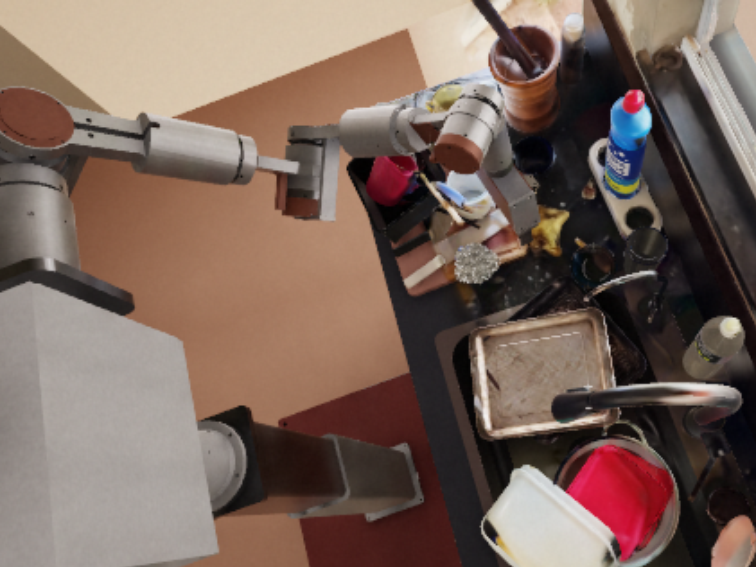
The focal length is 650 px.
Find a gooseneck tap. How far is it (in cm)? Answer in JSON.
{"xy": [715, 393], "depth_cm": 77.4}
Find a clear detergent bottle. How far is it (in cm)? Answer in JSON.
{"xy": [706, 365], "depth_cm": 105.3}
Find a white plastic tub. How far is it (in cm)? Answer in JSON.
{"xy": [552, 530], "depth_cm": 105.7}
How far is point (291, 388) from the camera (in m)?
2.365
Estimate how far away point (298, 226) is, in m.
2.567
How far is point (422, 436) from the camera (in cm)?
191.5
